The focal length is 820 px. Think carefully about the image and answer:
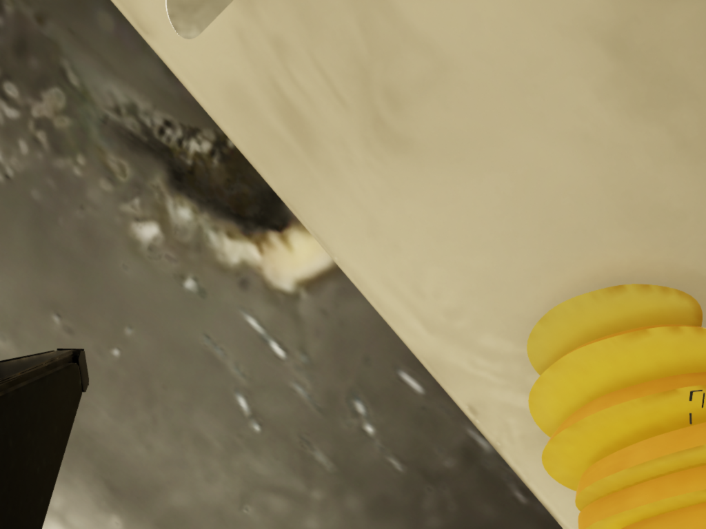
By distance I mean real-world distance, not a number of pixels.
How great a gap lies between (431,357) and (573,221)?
0.062m

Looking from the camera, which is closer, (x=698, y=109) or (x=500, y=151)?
(x=698, y=109)

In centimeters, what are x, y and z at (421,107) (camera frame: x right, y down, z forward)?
(1.7, -3.9, 20.5)

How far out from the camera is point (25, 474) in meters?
0.088

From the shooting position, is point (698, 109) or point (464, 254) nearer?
point (698, 109)

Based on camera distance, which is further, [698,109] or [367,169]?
[367,169]

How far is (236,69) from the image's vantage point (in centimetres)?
21.7

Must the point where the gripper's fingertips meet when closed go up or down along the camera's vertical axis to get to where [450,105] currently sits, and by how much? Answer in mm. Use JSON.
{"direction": "up", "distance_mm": 53}

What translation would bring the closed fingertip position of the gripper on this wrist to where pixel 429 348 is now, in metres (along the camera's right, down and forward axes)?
(0.017, 0.011, 0.136)

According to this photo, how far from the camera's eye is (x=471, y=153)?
0.207 m

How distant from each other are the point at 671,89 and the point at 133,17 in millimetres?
138

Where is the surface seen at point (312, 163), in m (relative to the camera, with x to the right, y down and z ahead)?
(-0.011, -0.028, 0.224)

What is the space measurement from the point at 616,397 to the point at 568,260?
0.037 m

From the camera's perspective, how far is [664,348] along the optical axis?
0.665 ft

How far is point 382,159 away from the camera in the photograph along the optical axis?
21.6cm

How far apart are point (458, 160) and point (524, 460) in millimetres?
100

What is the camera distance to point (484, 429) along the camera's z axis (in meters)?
0.251

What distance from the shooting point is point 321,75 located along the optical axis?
0.688 ft

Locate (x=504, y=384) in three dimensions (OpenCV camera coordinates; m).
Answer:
(0.044, 0.035, 0.240)

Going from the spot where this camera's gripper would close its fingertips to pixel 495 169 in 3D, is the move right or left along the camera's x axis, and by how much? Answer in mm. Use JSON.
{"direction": "right", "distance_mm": 30}

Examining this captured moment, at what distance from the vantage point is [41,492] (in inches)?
3.64

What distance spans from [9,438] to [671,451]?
0.531 ft

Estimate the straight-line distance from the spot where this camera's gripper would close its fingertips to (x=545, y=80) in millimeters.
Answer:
111

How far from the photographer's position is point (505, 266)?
0.722ft
